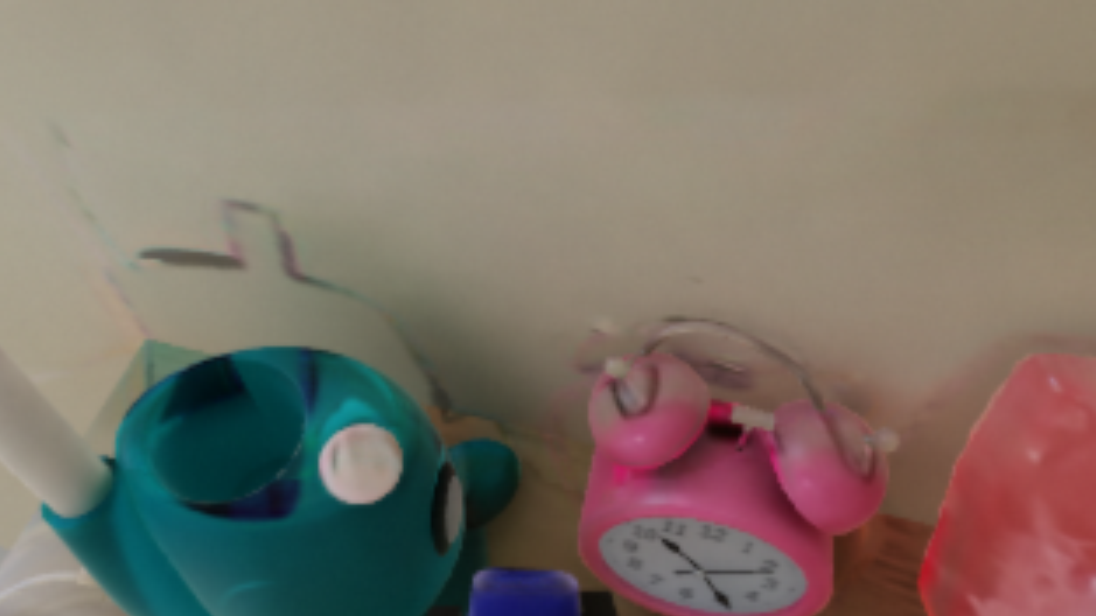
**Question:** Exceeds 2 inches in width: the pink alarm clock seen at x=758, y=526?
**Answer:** Yes.

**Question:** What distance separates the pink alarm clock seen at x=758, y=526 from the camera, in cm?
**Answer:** 24.3 centimeters.

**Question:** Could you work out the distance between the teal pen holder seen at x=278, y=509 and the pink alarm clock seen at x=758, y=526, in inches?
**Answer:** 5.6 inches.

